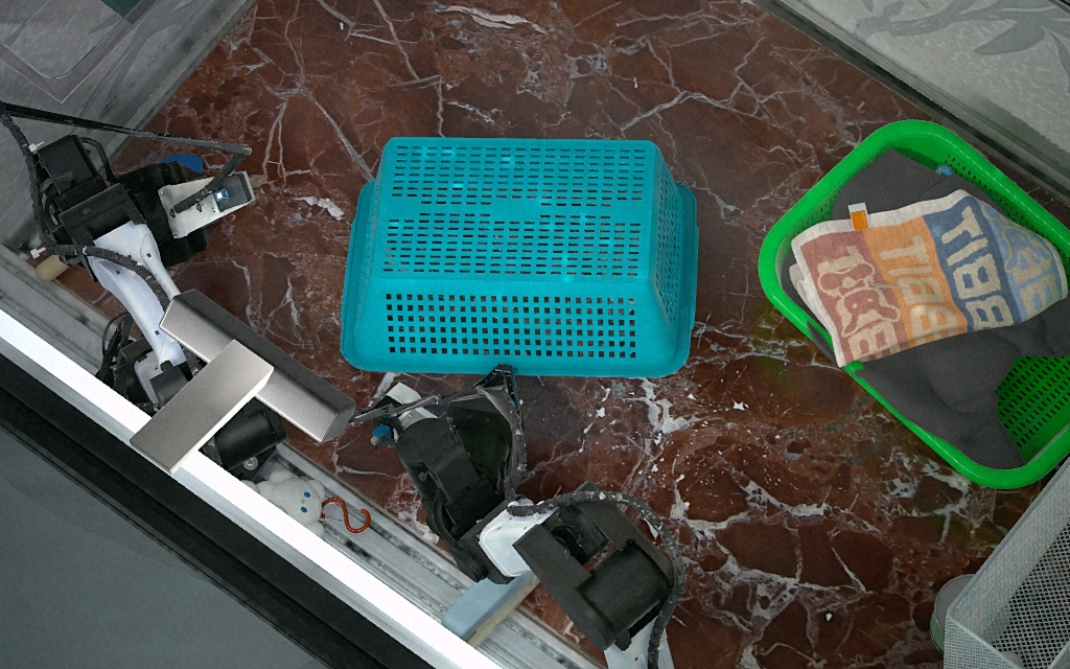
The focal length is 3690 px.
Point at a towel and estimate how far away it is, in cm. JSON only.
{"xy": [941, 271], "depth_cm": 373.8}
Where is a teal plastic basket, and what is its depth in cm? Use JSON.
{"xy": [665, 348], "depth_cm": 368.5}
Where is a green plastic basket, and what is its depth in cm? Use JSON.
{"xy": [903, 136], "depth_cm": 380.4}
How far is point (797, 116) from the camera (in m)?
3.919
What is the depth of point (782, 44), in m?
3.951
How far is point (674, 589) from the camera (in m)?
3.293
